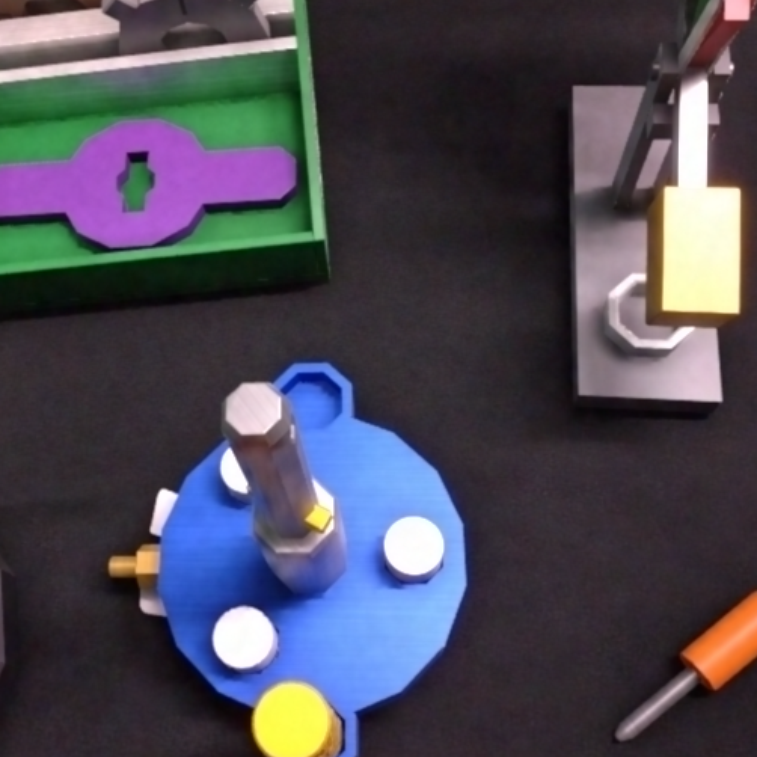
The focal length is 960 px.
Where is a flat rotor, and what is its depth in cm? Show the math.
Position in the image: (139, 32)
Endpoints: (116, 20), (257, 3)
Size in pixels = √((257 − 116)² + (20 − 3)²) = 142 px
Real size ≈ 5.3 cm
Depth = focal length × real size / size in pixels = 960 × 5.3 / 142 = 35.8 cm
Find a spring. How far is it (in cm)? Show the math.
Position in the image: (284, 738)
Endpoints: (264, 753), (327, 703)
Size in pixels = √((327 − 264)² + (753 − 703)²) = 80 px
Real size ≈ 2.0 cm
Depth = focal length × real size / size in pixels = 960 × 2.0 / 80 = 24.0 cm
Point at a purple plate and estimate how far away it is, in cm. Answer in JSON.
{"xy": [183, 202], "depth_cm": 36.4}
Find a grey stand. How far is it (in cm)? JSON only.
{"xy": [641, 216], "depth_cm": 35.7}
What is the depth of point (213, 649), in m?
0.30
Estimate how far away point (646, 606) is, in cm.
31.6
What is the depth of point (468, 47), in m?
0.41
